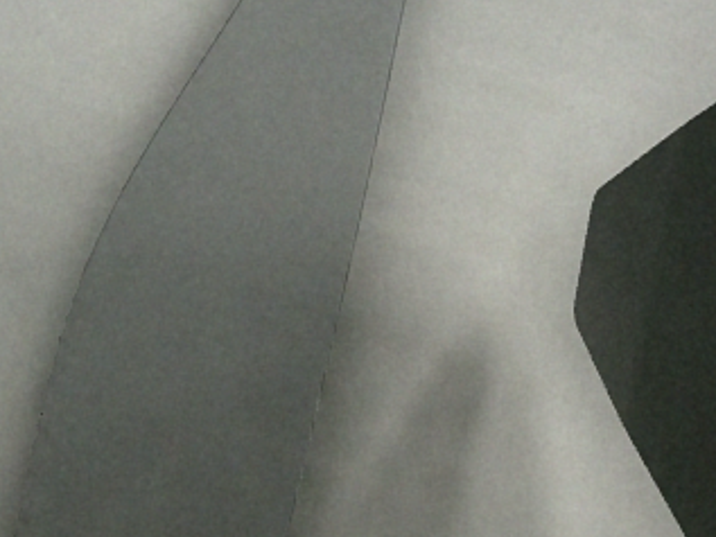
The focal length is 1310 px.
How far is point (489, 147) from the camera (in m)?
0.123
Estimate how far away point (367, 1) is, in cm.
12.4
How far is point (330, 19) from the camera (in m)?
0.123
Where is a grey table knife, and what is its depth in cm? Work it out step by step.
Position in the image: (265, 217)
Endpoints: (128, 177), (358, 230)
Size in the image = sqrt((358 - 128)^2 + (230 - 177)^2) = 236 px
Real size: about 2.1 cm
Distance from the camera = focal length * real size / size in the image = 1310 * 2.1 / 236 = 11.7 cm
